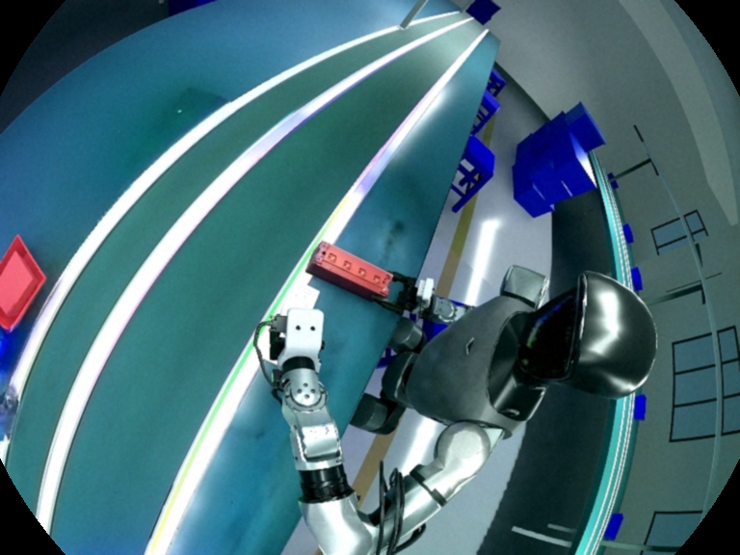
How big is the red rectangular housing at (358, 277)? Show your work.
True span ≈ 18.6 cm
Edges: (311, 254), (389, 293)
Span in pixels = √((389 - 311)² + (293 - 254)²) = 87 px
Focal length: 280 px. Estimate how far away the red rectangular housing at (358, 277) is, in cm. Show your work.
Depth = focal length · true span / span in pixels = 280 · 18.6 / 87 = 59.9 cm
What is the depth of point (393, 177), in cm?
81.5
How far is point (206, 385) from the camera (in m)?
0.451
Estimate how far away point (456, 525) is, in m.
1.341
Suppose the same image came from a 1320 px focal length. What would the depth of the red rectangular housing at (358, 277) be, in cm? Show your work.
Depth = focal length · true span / span in pixels = 1320 · 18.6 / 87 = 282.2 cm
